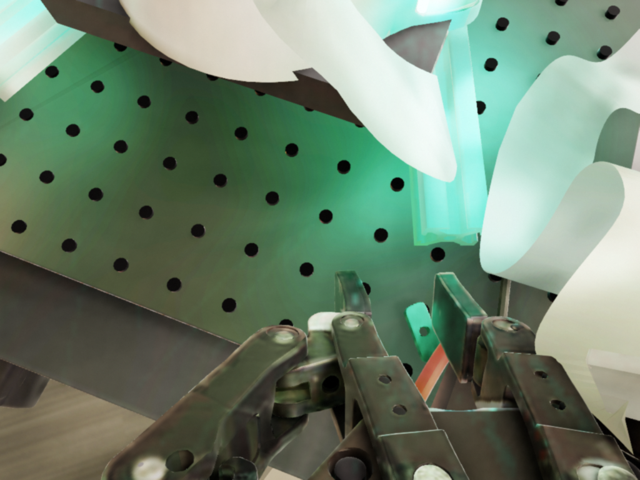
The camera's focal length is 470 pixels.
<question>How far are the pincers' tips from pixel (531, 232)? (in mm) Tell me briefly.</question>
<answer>Looks like 60 mm.</answer>
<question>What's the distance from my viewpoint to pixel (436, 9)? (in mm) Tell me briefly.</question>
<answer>Approximately 181 mm.</answer>
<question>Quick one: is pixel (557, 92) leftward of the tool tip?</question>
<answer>No</answer>
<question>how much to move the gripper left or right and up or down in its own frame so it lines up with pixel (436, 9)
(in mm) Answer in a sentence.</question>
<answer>Shift 18 mm to the right and 103 mm up.</answer>
